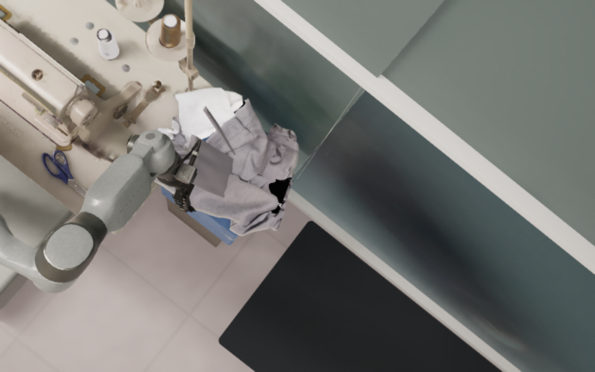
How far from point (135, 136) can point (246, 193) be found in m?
0.41

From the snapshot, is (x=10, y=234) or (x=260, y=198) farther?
(x=260, y=198)

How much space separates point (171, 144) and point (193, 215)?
2.029 ft

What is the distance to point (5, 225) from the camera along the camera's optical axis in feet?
3.73

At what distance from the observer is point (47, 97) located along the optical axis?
1.51m

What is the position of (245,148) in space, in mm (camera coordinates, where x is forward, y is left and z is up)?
(1781, 151, 109)

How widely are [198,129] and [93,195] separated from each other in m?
0.56

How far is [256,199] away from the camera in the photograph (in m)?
1.75

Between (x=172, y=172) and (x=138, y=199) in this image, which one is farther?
(x=172, y=172)

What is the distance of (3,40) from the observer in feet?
4.96

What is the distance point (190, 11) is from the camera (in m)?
1.30

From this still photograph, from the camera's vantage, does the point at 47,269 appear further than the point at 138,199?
No

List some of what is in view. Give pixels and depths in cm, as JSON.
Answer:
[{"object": "brown thread cone", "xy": [166, 37], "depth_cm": 154.5}, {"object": "white cylinder", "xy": [108, 49], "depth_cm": 170.0}, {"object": "cream sewing machine", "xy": [77, 109], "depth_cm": 151.9}, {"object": "blue handled scissors", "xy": [81, 191], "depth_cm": 167.9}]

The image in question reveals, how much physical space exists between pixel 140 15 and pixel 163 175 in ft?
1.52

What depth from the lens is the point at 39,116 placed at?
1.64 metres

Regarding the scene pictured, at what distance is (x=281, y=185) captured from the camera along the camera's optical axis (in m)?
1.77

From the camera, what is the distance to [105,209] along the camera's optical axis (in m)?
1.24

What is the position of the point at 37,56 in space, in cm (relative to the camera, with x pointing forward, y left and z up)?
(152.4, 64.4, 32.2)
